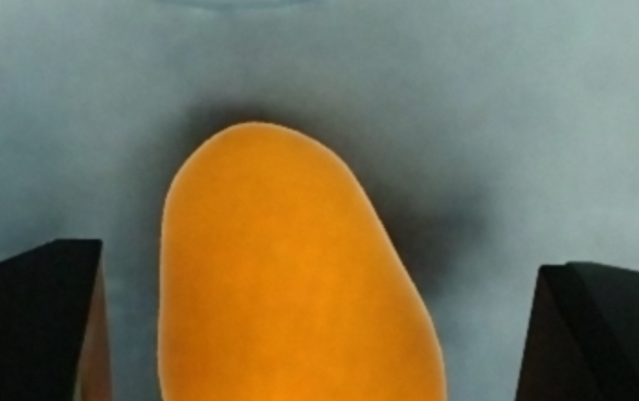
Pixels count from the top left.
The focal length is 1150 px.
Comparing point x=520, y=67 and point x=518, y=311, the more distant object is point x=518, y=311.
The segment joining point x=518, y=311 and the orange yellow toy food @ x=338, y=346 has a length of 42 millimetres.
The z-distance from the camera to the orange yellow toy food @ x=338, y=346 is 116 millimetres.
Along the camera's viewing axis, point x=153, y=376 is 145 millimetres out.
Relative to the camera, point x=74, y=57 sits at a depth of 124 millimetres.
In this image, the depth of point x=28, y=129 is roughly 130 millimetres.
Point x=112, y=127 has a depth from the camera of 130 millimetres.
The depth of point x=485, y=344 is 154 millimetres.
